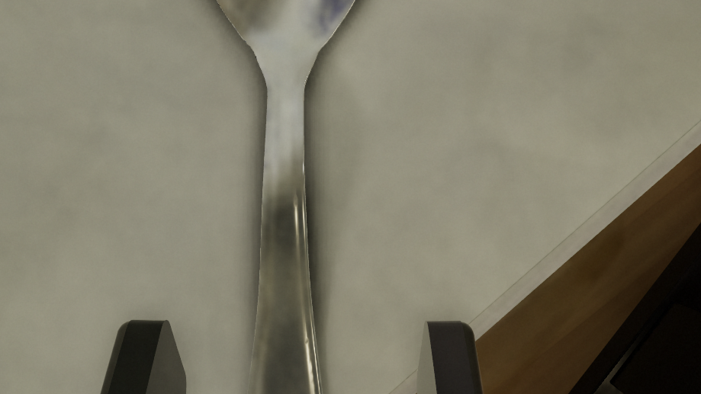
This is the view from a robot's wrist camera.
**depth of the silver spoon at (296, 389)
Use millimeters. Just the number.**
154

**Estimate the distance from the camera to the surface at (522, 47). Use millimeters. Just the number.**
152

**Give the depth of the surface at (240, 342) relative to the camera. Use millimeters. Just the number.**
156

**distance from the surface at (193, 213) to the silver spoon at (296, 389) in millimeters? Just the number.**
47

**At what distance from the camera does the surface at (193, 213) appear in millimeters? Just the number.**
154

